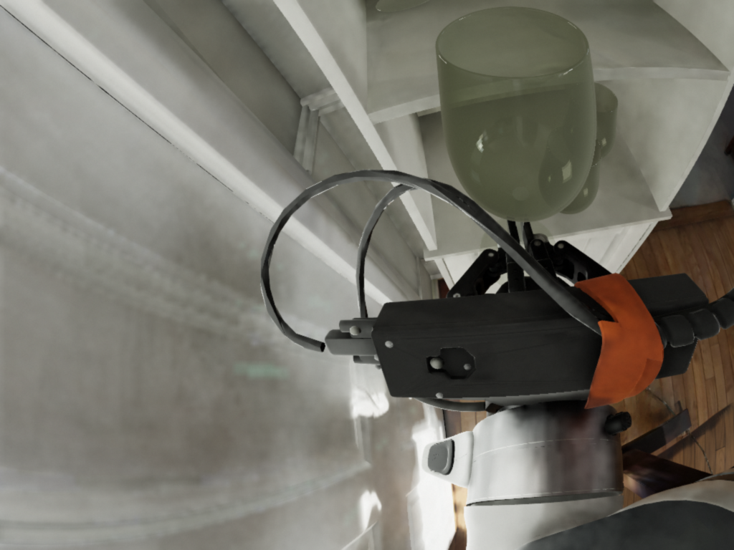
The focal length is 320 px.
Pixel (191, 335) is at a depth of 246 mm.
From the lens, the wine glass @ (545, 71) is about 145 mm away.
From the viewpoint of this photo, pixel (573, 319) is 90 mm away.
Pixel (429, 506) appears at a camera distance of 713 mm.
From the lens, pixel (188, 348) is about 239 mm away.
